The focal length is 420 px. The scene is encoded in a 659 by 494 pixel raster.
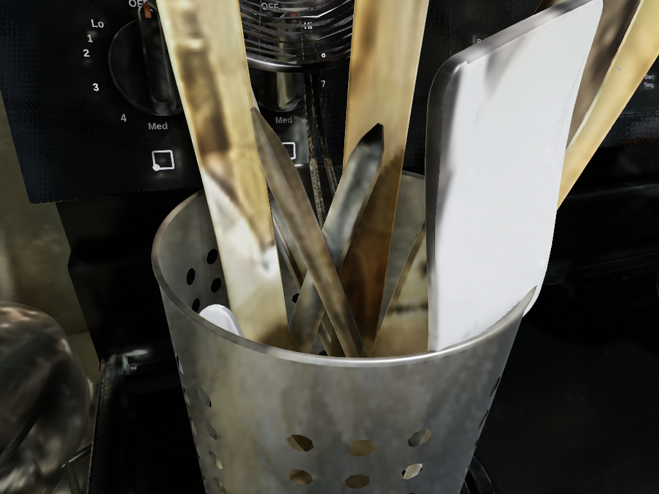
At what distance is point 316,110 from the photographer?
0.607ft

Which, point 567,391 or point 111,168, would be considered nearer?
point 111,168

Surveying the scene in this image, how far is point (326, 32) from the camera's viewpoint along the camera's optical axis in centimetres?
26.2

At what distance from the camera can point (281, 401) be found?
0.099 metres

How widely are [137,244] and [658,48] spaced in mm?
307

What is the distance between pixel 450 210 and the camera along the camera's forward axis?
6.9 centimetres

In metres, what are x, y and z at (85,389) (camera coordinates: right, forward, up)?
(-0.201, 0.345, -0.117)

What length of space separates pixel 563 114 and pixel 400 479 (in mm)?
100

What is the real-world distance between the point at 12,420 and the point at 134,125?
203 millimetres

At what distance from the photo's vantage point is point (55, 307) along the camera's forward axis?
0.404 meters

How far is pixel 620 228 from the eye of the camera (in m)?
0.470

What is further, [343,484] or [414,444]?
[414,444]

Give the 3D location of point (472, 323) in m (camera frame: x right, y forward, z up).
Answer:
(0.033, 0.096, -0.017)

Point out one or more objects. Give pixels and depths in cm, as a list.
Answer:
- white spatula [490,229]: 8.2 cm
- silver perforated utensil holder [363,392]: 9.4 cm
- kitchen utensil [275,152]: 8.2 cm
- round wire strainer [264,62]: 17.5 cm
- slim grey metallic utensil [362,175]: 14.0 cm

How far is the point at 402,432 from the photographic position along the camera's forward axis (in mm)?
105

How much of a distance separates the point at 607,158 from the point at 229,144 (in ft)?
1.418

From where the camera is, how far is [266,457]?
4.46 inches

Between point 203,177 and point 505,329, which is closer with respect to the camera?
point 505,329
